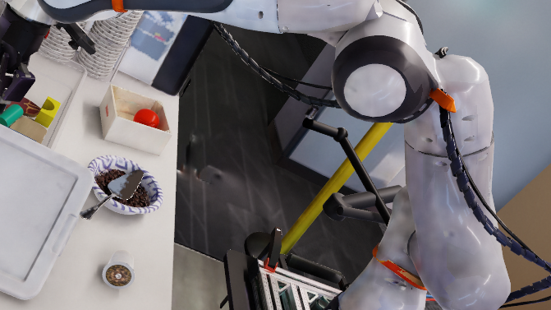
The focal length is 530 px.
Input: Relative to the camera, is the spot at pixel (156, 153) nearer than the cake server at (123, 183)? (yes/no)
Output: no
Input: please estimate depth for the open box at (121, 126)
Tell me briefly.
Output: Maybe 1.056 m.
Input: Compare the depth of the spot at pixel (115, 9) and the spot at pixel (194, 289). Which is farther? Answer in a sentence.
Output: The more distant is the spot at pixel (194, 289).
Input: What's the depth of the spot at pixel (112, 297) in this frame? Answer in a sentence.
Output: I'd say 0.764 m.
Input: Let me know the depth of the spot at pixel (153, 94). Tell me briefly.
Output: Approximately 1.352 m.
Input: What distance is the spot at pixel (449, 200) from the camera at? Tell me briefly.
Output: About 0.746 m.
